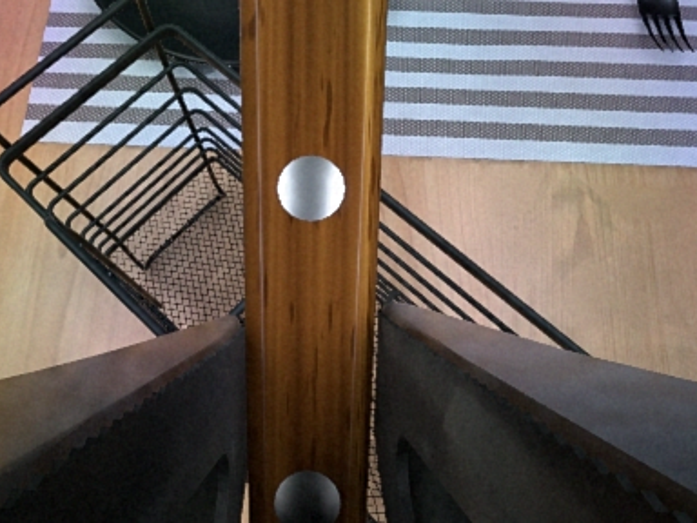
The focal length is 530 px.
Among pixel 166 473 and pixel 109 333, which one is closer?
pixel 166 473

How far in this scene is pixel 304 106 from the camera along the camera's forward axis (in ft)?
0.19

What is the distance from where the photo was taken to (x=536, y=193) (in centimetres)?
31.9

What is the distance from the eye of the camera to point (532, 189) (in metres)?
0.32

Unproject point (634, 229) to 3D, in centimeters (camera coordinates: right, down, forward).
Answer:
(16.2, -1.8, 31.5)

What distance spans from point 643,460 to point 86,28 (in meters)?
0.19

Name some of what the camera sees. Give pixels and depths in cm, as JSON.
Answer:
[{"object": "fork", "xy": [652, 8], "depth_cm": 35.3}, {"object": "black wire basket", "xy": [95, 266], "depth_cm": 14.1}, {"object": "utensil", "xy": [329, 189], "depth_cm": 5.8}]

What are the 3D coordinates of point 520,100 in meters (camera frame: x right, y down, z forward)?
(0.104, -0.098, 0.333)

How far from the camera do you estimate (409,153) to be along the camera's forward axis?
1.048ft

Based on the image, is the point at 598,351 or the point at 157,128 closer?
the point at 598,351

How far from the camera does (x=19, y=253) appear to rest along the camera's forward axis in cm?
29.2

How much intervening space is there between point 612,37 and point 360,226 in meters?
0.36

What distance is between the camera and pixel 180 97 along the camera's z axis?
0.741ft

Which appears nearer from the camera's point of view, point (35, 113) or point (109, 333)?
point (109, 333)

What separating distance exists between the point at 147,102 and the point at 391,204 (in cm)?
21.6

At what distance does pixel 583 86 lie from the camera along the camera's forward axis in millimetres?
338

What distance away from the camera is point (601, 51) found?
34.6 cm

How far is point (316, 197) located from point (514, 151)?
0.29m
